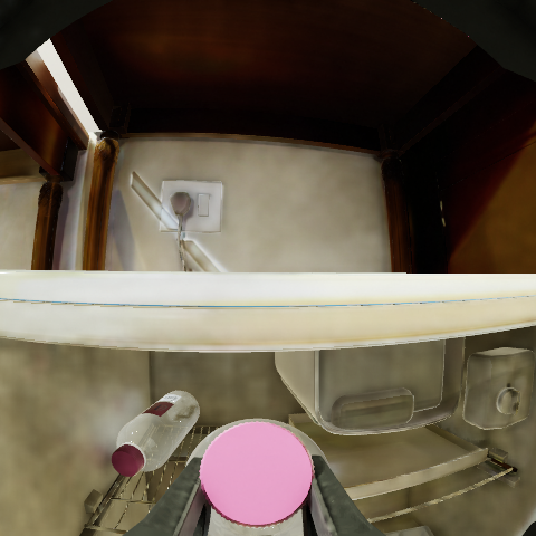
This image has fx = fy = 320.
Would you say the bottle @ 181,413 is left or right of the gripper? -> left
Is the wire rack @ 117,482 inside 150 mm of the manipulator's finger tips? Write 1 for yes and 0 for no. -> 0
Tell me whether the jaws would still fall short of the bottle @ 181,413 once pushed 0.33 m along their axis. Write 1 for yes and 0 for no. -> 0
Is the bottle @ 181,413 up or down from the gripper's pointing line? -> down
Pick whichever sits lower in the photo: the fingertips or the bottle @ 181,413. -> the fingertips
